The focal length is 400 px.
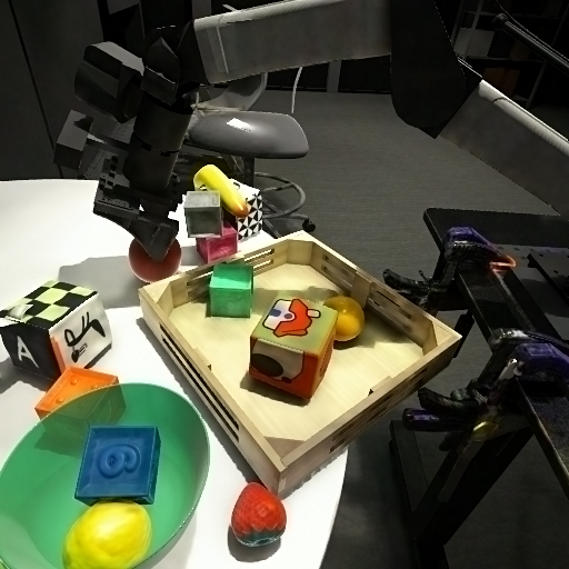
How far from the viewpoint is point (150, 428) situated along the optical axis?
13.40 inches

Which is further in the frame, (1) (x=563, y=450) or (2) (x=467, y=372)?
(2) (x=467, y=372)

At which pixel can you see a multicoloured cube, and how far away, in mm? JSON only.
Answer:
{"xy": [297, 345], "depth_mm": 413}

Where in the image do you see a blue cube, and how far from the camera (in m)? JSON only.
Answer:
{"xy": [120, 455], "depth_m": 0.325}

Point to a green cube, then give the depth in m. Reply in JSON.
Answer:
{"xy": [237, 292], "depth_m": 0.531}

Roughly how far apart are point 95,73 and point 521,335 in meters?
0.538

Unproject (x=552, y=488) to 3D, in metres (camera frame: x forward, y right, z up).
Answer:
(1.149, 0.773, -0.587)

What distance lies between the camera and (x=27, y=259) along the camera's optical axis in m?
0.638

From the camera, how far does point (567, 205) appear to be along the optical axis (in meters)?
0.408

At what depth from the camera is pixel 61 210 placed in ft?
2.519

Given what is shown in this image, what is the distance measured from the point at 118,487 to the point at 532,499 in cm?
123.8

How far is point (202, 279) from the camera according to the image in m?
0.569

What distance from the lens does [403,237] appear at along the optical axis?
2.244 m

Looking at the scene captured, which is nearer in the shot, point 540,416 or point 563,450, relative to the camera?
point 563,450

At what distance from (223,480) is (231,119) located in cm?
170.1

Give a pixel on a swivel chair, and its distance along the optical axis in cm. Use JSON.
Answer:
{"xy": [275, 136], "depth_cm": 169.2}

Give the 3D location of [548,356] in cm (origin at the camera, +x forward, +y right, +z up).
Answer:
(39.5, 26.1, -7.1)

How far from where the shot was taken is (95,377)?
15.88 inches

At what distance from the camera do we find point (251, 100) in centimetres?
210.6

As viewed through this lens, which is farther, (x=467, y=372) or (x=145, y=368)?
(x=467, y=372)

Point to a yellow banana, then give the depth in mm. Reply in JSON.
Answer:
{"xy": [210, 173], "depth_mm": 665}

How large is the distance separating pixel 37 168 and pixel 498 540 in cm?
229.6

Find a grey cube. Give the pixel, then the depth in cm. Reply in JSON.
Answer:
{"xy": [199, 220], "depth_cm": 60.5}
